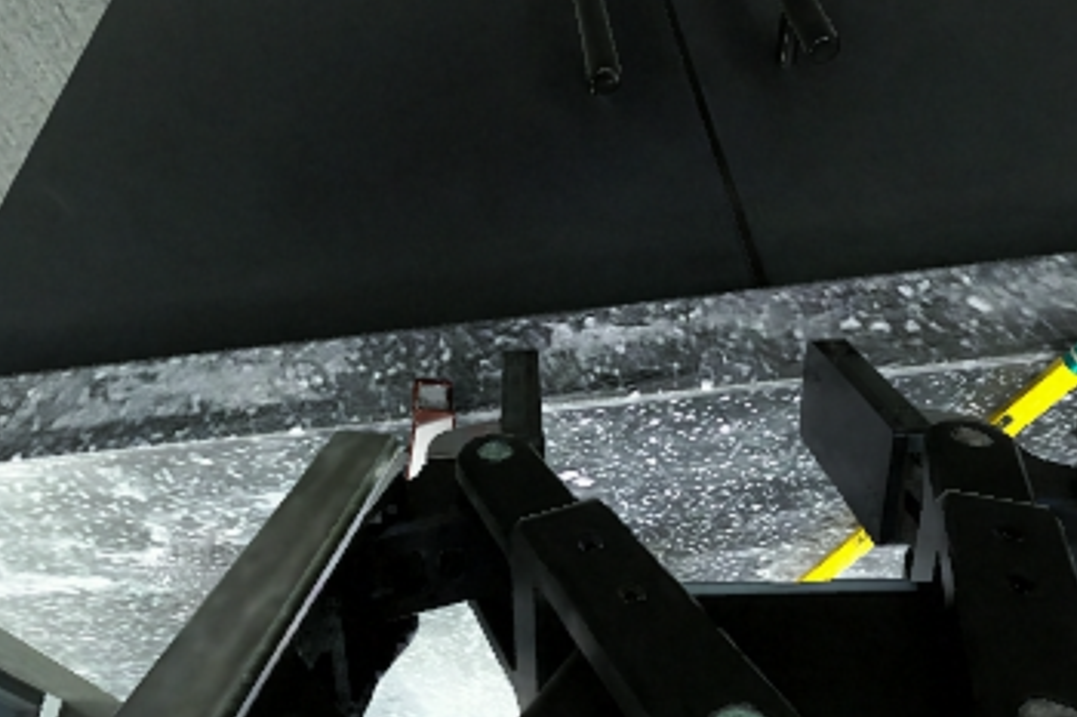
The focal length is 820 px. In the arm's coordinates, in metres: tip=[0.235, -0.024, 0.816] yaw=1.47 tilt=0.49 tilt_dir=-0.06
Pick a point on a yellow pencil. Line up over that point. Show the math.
Yellow pencil: at (1016, 420)
Going straight down, the gripper lands: above the image
Gap right in the image ≈ 0.110 m
Gap up in the image ≈ -0.066 m
Image right, in the arm's axes = (cos(yaw), sin(yaw)) = (cos(1.47), sin(1.47)) = (0.101, 0.995)
Image up, in the arm's axes = (-sin(yaw), cos(yaw)) = (-0.995, 0.101)
Move = gap right * image right + gap up * image up = 0.110 * (0.101, 0.995) + (-0.066) * (-0.995, 0.101) = (0.077, 0.103) m
New position = tip + move = (0.235, -0.024) + (0.077, 0.103) = (0.312, 0.079) m
Distance to move = sqrt(0.077^2 + 0.103^2) = 0.129 m
Lined up before the move (within 0.02 m)? 0.129 >= 0.02, so no
